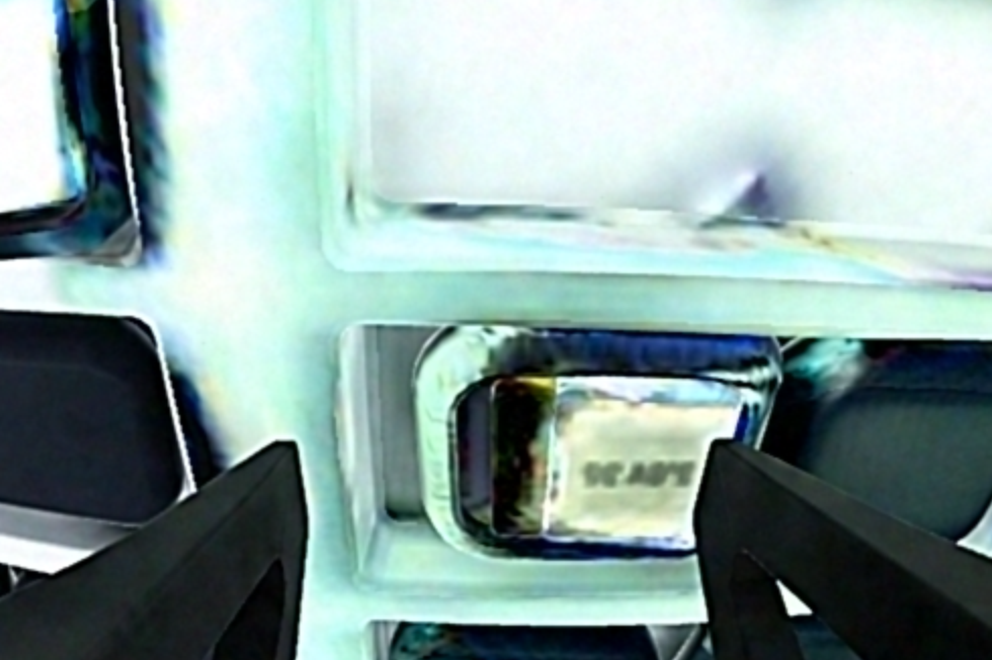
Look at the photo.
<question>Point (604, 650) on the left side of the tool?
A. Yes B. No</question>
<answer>B</answer>
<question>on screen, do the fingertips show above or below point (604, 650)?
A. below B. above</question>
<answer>B</answer>
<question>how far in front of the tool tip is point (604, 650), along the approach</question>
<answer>0.4 inches.</answer>
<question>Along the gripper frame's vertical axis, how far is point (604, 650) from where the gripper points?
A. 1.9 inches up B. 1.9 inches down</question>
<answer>B</answer>
